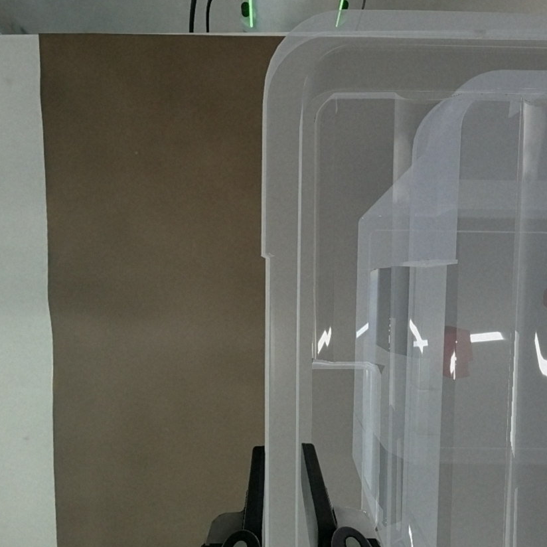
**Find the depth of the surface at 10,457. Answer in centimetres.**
25.8 cm

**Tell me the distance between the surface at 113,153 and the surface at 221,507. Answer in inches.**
20.3 in

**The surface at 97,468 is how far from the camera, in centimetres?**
25.8 cm

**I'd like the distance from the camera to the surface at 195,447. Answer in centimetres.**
26.5 cm

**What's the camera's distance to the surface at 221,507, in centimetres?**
26.0 cm

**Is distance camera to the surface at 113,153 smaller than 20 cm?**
No

